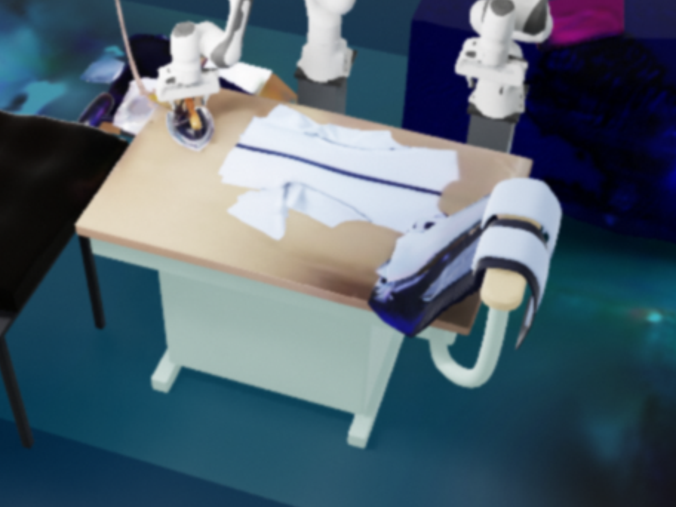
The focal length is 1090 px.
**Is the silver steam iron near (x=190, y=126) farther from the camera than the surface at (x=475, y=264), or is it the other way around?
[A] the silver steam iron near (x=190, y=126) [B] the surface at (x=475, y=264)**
A

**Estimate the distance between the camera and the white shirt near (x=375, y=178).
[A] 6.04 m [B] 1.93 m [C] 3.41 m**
C

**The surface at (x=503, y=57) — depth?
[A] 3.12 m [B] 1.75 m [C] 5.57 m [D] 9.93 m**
A

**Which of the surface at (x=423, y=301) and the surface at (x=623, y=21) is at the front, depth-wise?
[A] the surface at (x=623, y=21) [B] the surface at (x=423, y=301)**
B

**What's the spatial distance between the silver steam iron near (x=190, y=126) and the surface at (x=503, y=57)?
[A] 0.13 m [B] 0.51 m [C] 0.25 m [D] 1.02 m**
D

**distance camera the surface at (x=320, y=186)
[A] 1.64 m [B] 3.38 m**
B

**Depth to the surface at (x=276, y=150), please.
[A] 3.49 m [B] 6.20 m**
A

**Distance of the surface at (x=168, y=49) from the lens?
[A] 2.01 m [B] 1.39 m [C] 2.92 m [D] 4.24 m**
D

